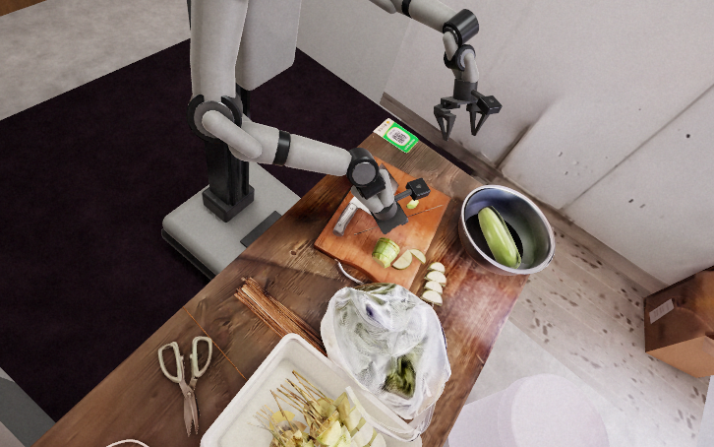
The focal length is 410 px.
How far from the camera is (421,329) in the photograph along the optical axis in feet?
2.892

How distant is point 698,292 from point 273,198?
1.905 m

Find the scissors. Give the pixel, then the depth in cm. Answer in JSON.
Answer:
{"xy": [192, 410], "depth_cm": 76.7}

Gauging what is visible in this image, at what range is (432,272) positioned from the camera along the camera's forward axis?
3.404 feet

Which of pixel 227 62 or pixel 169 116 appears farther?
pixel 169 116

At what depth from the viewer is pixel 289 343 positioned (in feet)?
2.503

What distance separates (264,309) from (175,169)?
1.242 m

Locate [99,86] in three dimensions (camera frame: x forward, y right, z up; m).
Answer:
(2.007, -1.277, 0.681)

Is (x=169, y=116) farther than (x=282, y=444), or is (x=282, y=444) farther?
(x=169, y=116)

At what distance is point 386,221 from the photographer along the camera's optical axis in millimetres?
929

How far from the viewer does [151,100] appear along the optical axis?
6.679 ft

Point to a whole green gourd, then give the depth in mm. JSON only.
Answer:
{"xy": [503, 254], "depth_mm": 1068}

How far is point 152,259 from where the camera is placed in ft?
5.360

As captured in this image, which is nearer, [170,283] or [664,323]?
[170,283]

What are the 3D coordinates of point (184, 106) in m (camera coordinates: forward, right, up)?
(2.064, -0.879, 0.593)

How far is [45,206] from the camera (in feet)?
5.383

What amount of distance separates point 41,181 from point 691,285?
288.3 centimetres

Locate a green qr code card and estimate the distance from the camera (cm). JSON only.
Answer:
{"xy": [389, 126], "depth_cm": 128.2}

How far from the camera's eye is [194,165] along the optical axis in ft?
6.236

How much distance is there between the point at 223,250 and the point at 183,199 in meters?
0.442
